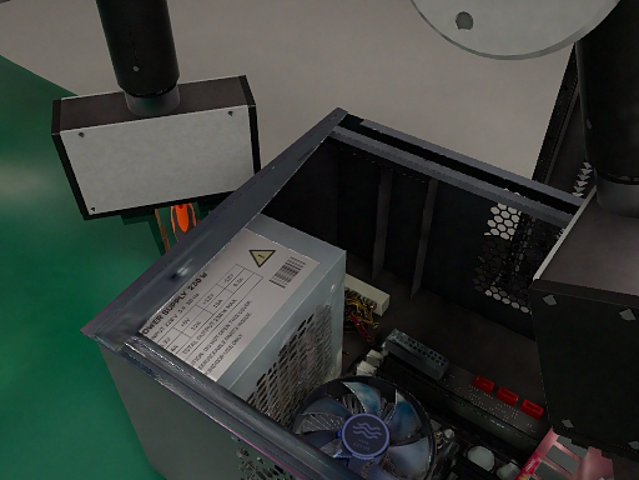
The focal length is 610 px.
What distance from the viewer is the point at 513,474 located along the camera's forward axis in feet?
1.404

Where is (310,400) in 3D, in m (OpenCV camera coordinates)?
(-0.006, 0.111, 0.419)

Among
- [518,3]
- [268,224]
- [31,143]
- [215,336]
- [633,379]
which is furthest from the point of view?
[31,143]

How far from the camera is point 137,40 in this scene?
1.252 feet

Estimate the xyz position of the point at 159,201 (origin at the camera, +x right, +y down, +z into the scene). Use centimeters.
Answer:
(-12.6, -3.0, 47.6)

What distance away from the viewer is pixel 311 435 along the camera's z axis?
0.404 metres

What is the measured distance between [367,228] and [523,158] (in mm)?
1562

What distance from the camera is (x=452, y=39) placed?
147mm

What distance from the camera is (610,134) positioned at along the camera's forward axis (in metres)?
0.227

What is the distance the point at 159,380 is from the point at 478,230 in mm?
289

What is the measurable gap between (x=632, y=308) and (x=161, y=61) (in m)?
0.318

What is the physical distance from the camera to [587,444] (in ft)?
0.847

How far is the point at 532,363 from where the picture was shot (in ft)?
1.695

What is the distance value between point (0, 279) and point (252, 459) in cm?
40.9

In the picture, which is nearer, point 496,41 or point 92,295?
point 496,41

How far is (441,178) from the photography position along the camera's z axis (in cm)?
44.8

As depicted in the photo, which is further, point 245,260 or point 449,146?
point 449,146

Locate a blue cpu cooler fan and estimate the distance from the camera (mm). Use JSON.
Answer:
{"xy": [397, 441], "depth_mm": 403}
